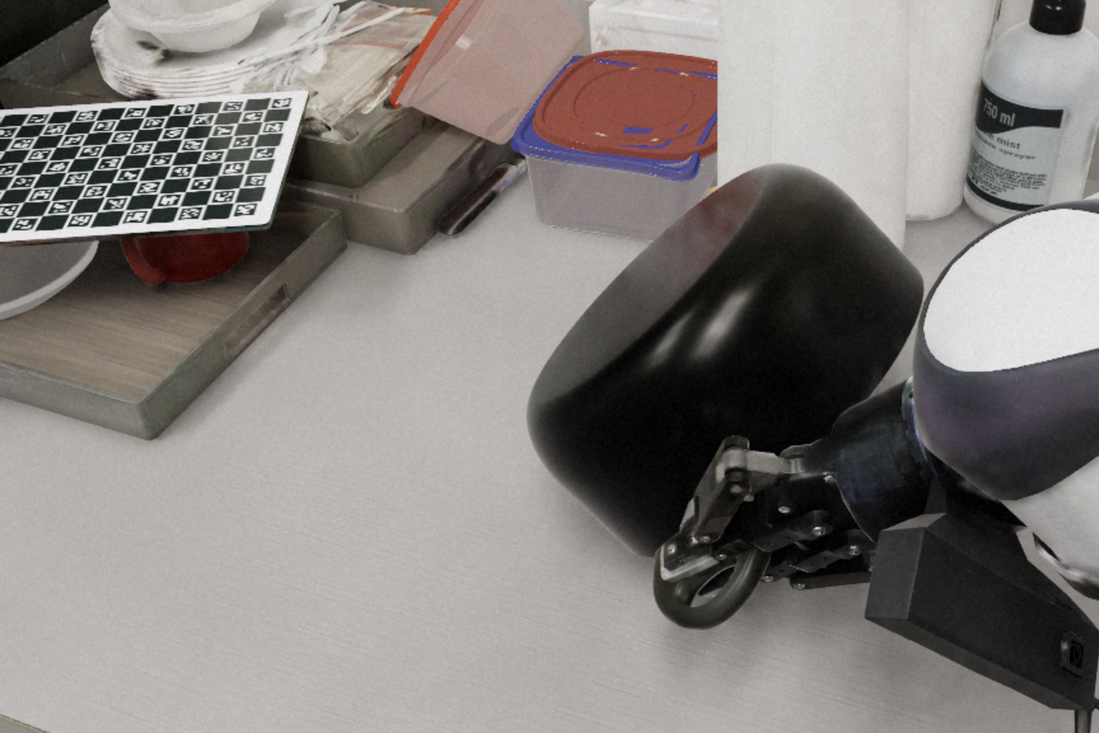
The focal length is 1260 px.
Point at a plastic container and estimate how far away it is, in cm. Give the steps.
Pixel: (523, 41)
Endpoints: (441, 28), (540, 94)
Size in pixels = √((540 − 441)² + (94 − 28)²) = 119 px
Physical size ≈ 9.6 cm
Distance = focal length × physical size / size in pixels = 1260 × 9.6 / 119 = 101.6 cm
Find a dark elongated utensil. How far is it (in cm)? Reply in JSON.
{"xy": [483, 195], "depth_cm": 110.2}
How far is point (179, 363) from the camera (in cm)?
89.9
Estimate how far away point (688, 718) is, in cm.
70.7
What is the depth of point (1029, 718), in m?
0.70
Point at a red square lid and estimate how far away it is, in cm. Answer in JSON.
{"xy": [664, 99], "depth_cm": 107.1}
